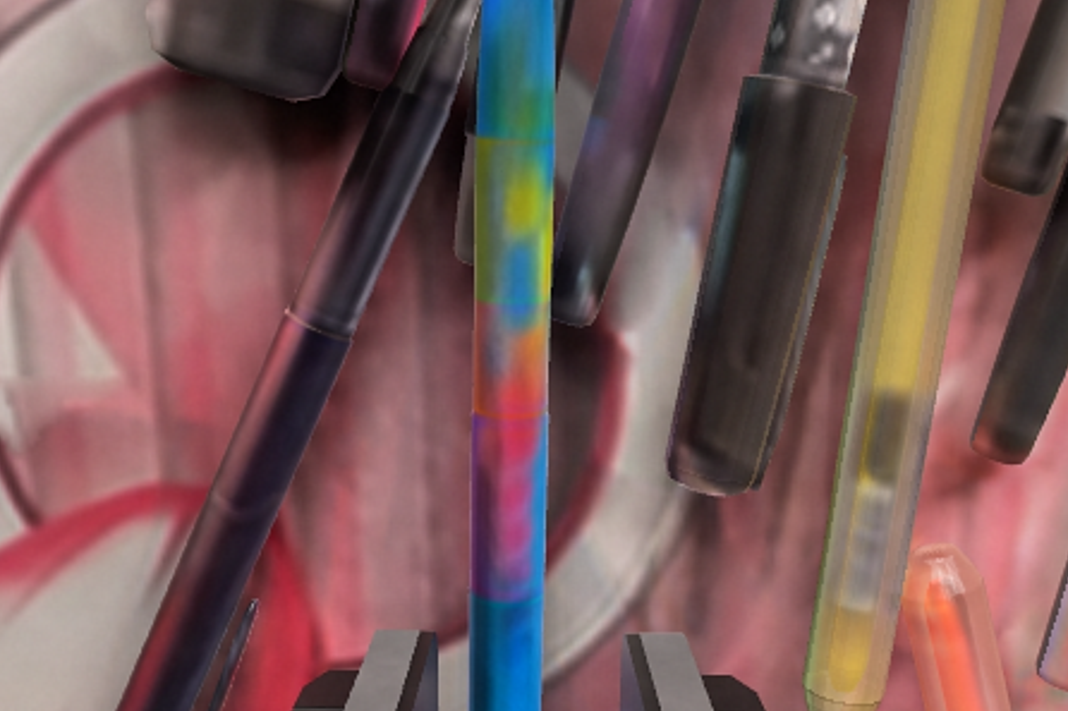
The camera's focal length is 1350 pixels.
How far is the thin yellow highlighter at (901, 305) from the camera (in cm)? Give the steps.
Actual span ≈ 1.0 cm
Edge pixels: (862, 298), (950, 314)
Span in pixels = √((950 - 862)² + (314 - 298)²) = 89 px
Depth = focal length · actual span / span in pixels = 1350 · 1.0 / 89 = 15.2 cm
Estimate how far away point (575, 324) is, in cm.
15.9
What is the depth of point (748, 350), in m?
0.154
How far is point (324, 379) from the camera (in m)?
0.161
